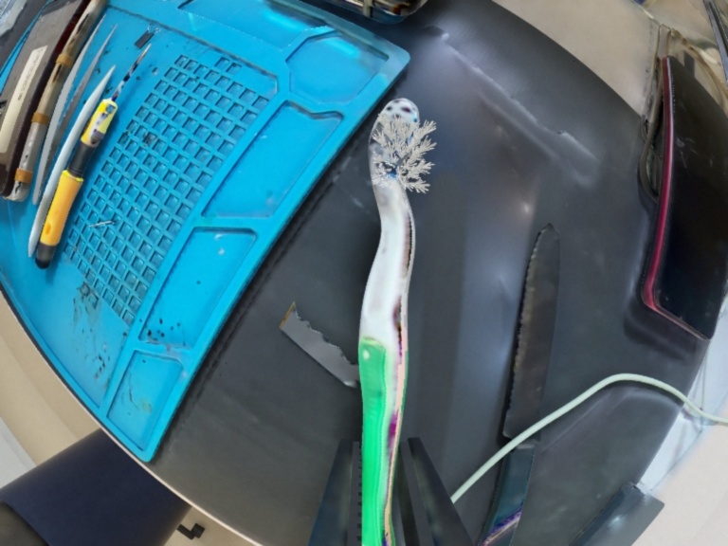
(1) I'm wondering how far the silver metal tweezers near [55, 142] is from the white stick near [102, 83].
Solution: 47 mm
(2) What is the depth value of the knife near [541, 262]?
Solution: 125 mm
(3) Guess how far the red edged phone near [689, 242] is from the lens.
Solution: 111 mm
